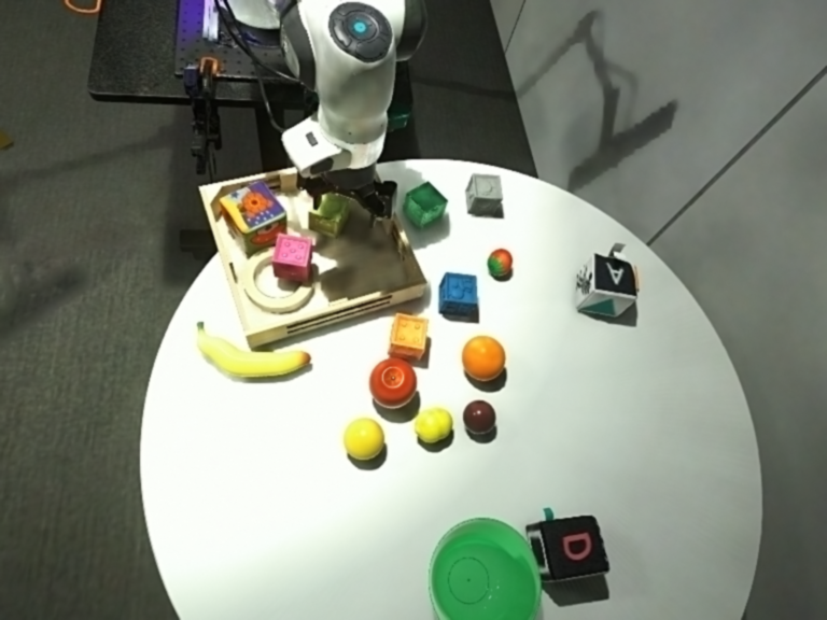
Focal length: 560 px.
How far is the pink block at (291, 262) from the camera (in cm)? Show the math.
True size: about 7.0 cm
Edges: (288, 278), (296, 236)
Apparent size = sqrt((296 - 288)^2 + (278 - 236)^2) = 43 px
Depth = focal length * true size / apparent size = 560 * 7.0 / 43 = 91.2 cm
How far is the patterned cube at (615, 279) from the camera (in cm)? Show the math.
True size: about 10.5 cm
Edges: (576, 279), (638, 279)
Apparent size = 638 - 576 = 62 px
Depth = focal length * true size / apparent size = 560 * 10.5 / 62 = 94.8 cm
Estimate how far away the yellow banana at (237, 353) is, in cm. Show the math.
True size: about 14.9 cm
Edges: (196, 342), (293, 370)
Apparent size = sqrt((293 - 196)^2 + (370 - 342)^2) = 101 px
Depth = focal length * true size / apparent size = 560 * 14.9 / 101 = 82.6 cm
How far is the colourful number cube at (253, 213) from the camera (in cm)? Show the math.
True size: about 9.9 cm
Edges: (241, 189), (270, 245)
Apparent size = sqrt((270 - 241)^2 + (245 - 189)^2) = 63 px
Depth = focal length * true size / apparent size = 560 * 9.9 / 63 = 88.0 cm
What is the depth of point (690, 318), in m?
1.03
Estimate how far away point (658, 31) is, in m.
1.37
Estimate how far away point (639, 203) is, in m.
1.48
